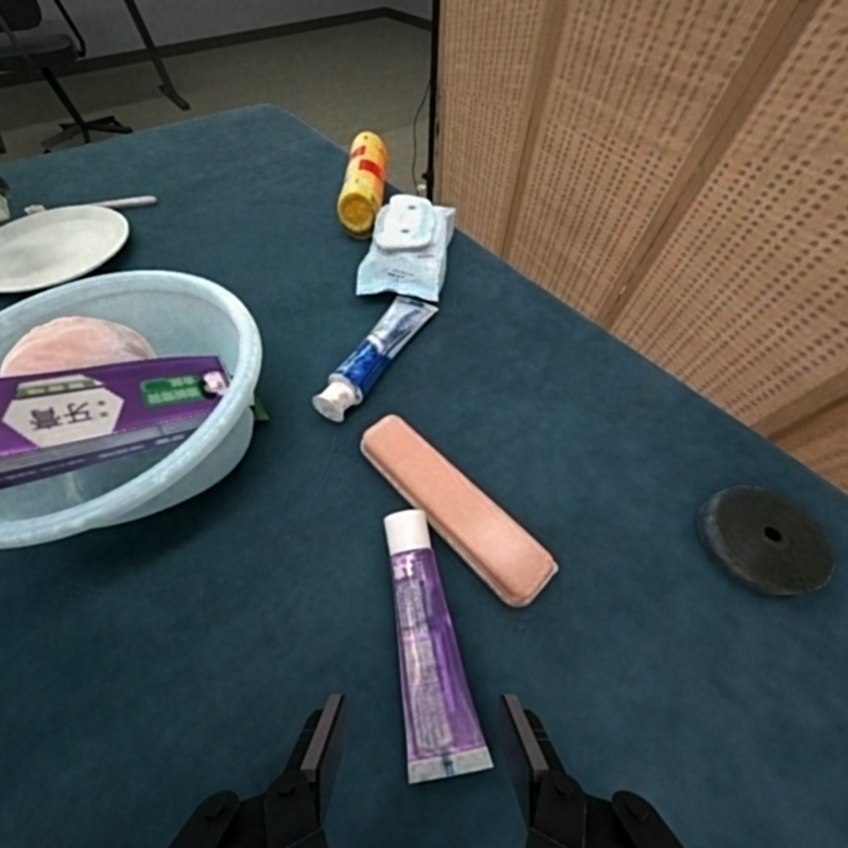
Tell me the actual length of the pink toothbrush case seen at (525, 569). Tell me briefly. 0.188 m, roughly.
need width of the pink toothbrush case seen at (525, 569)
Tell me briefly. Maybe 0.045 m.
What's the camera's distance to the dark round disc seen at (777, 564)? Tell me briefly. Maybe 0.238 m.
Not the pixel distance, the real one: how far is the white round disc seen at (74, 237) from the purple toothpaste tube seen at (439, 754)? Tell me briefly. I get 0.795 m.
